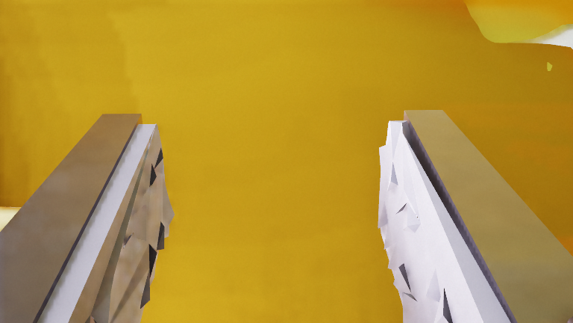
Prompt: Give the depth of point (153, 99) relative to the camera. Roughly is fine.
Response: I'd say 6 in.

Prompt: how far away is point (121, 11) from the camera in this shot
Roughly is fine.
Response: 7 in, roughly.

Prompt: Could you tell me how far apart point (151, 183) and point (545, 63) really are? Roughly is fine.
Response: About 6 in.

Prompt: Range to point (466, 49)? Roughly is fine.
Response: That's 7 in.

Prompt: what depth is point (60, 102) at
Roughly is fine.
Response: Looks like 6 in.

Prompt: What's the depth of point (406, 33) in this frame? Roughly is fine.
Response: Roughly 7 in.

